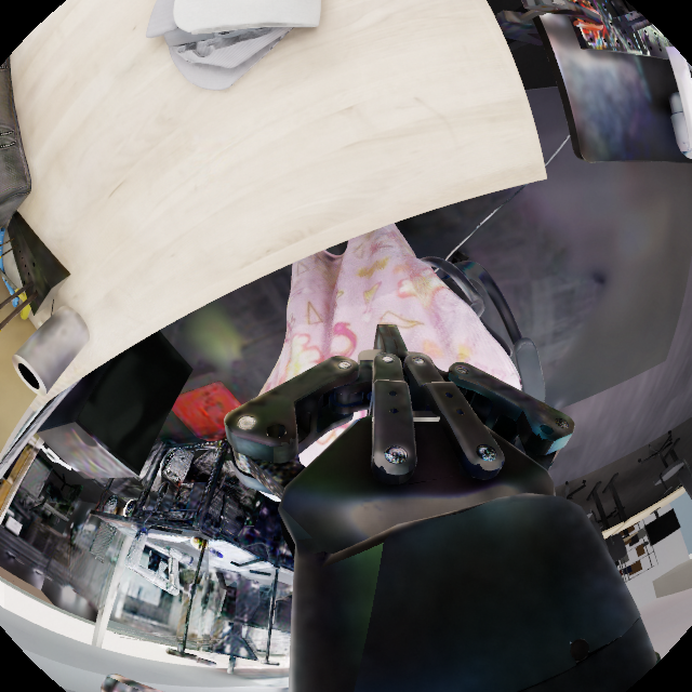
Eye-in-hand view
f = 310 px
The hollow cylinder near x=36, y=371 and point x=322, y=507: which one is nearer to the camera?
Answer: point x=322, y=507
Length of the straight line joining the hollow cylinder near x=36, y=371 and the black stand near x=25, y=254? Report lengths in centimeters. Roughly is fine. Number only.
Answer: 22
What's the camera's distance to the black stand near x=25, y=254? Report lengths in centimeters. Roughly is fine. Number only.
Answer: 32
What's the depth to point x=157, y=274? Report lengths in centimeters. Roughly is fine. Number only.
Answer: 39
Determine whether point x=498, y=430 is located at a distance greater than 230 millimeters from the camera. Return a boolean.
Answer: false
